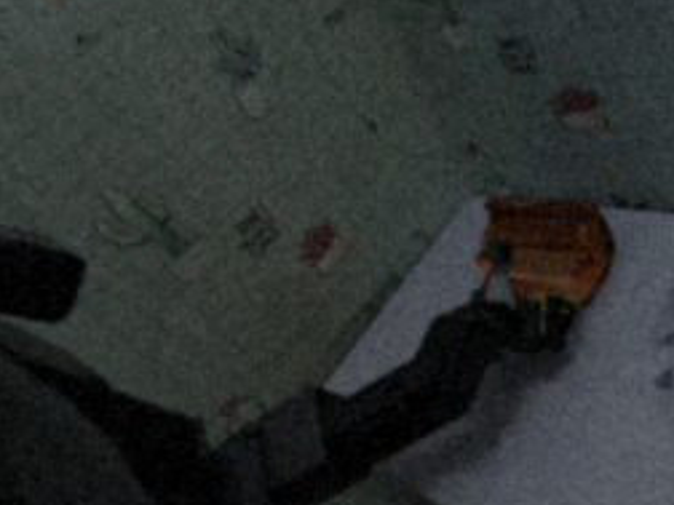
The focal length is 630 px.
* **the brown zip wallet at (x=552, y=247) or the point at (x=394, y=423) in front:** The point at (x=394, y=423)
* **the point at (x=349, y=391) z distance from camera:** 986 millimeters
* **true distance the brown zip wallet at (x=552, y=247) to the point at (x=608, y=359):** 229 millimeters
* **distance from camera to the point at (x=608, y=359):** 716 millimeters
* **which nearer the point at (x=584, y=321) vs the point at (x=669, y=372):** The point at (x=669, y=372)
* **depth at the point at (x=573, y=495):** 628 millimeters
